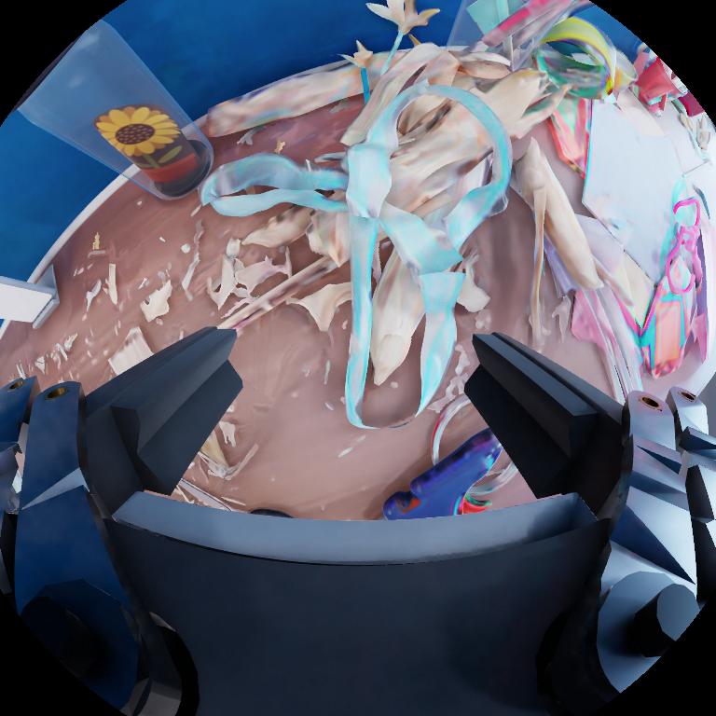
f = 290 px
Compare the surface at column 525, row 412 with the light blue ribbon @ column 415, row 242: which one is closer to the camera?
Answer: the surface at column 525, row 412
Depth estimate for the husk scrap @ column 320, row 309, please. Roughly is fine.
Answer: 8 in
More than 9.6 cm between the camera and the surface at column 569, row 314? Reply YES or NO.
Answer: YES
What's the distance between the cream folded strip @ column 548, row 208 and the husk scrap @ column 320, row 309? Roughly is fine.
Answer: 7 in
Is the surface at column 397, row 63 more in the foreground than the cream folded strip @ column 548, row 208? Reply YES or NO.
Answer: YES
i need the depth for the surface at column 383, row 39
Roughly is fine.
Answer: 6 in
